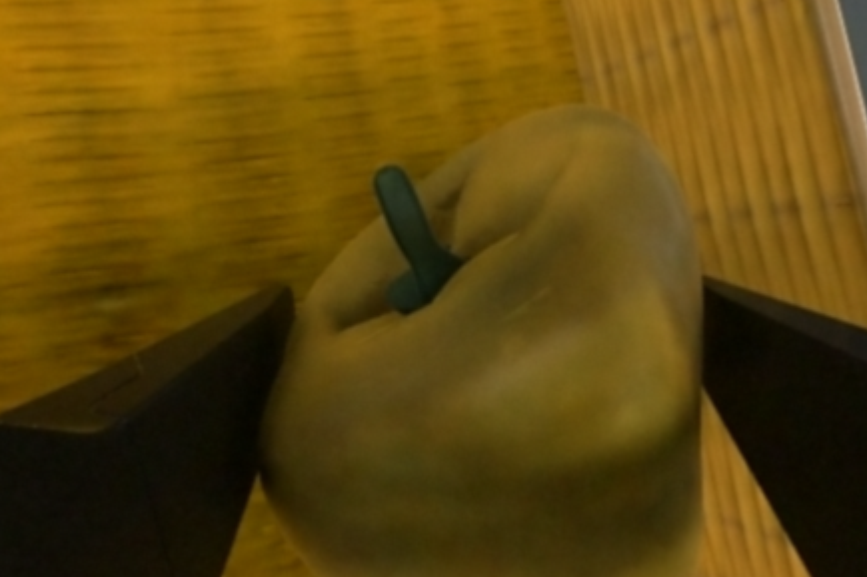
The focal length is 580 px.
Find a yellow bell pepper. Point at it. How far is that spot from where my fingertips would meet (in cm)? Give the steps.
Where the fingertips would meet: pixel (478, 307), depth ≈ 11.2 cm
Yellow bell pepper: pixel (456, 326), depth ≈ 7.2 cm
Ahead = object depth - fingertip depth = 7.2 - 11.2 = -4.0 cm
Right of the fingertips ≈ -0.5 cm
Down from the fingertips ≈ -0.1 cm
Total distance = √(ahead² + right² + down²) = √((-4.0)² + (-0.5)² + (-0.1)²) = 4.0 cm
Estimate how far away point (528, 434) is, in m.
0.070
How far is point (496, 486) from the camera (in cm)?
7.2
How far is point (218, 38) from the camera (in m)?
0.155
